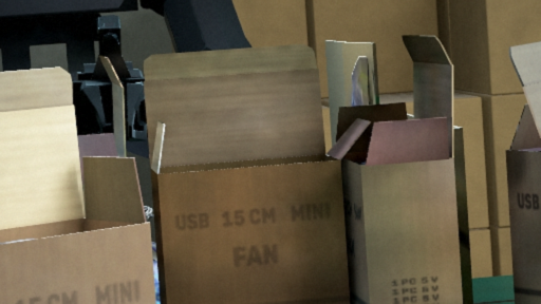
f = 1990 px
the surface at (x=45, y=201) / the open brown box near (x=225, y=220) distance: 1.5 ft.
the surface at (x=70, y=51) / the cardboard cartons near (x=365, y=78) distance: 2.3 ft.
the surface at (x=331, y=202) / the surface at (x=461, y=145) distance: 0.9 ft.
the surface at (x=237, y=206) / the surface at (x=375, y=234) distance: 0.5 ft.
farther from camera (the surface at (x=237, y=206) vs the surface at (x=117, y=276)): The surface at (x=237, y=206).
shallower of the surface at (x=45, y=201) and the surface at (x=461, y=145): The surface at (x=45, y=201).
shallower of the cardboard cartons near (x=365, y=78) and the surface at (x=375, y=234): The surface at (x=375, y=234).
